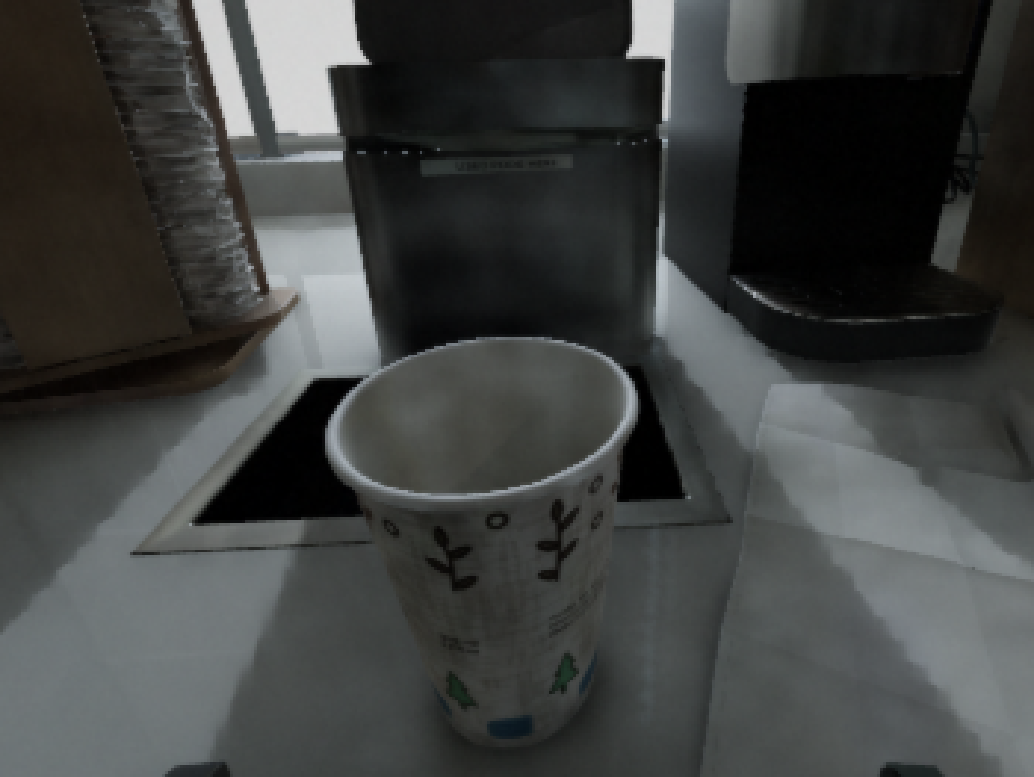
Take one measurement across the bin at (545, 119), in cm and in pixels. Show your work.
Real size ≈ 22.1 cm
Edges: (345, 146), (658, 128)
Size in pixels = sqrt((658 - 345)^2 + (146 - 128)^2) = 314 px
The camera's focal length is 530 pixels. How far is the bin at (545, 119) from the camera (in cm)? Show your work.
Distance = focal length * real size / size in pixels = 530 * 22.1 / 314 = 37.3 cm
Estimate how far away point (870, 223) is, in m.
0.481
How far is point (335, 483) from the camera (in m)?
0.444
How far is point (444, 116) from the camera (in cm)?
35.8
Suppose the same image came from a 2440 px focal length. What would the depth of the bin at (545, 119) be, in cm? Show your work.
Distance = focal length * real size / size in pixels = 2440 * 22.1 / 314 = 171.7 cm
